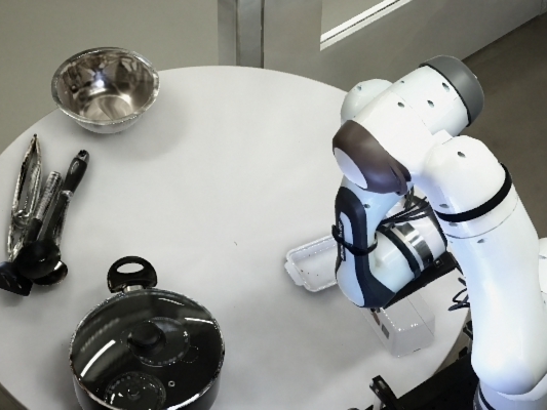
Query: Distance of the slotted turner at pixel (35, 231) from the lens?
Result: 3.14 meters
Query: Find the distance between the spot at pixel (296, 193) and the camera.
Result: 3.24 meters
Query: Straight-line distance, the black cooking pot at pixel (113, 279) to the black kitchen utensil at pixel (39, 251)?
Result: 0.22 meters
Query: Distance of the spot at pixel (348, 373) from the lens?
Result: 2.98 meters
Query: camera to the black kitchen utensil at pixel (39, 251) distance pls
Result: 3.13 meters
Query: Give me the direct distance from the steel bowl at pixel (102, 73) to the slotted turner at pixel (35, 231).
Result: 0.39 meters
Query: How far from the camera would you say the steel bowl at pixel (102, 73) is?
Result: 3.38 meters
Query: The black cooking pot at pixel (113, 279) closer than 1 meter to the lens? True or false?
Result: false
